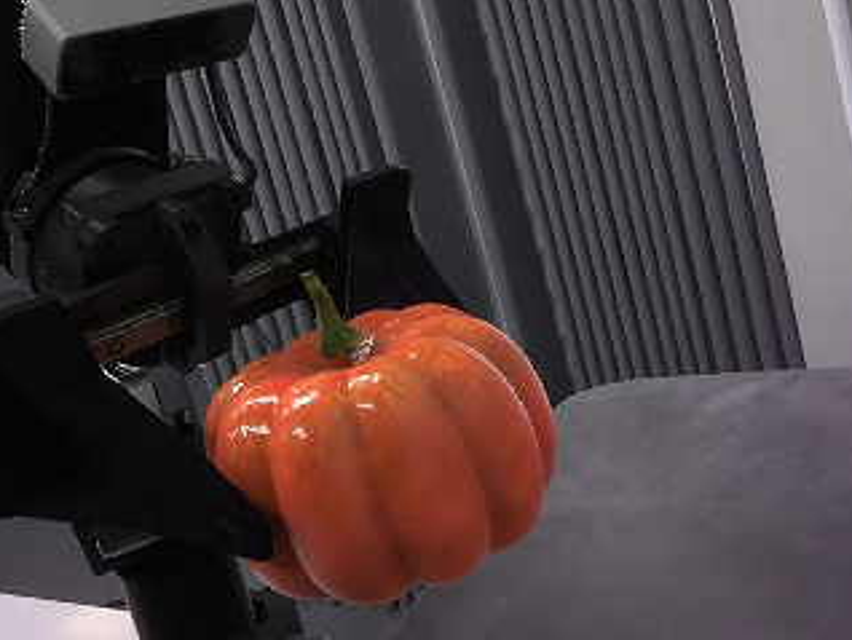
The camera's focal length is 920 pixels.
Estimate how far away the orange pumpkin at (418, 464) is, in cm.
21.1
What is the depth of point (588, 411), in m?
0.678
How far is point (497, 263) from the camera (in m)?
1.475
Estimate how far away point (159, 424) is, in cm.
21.3
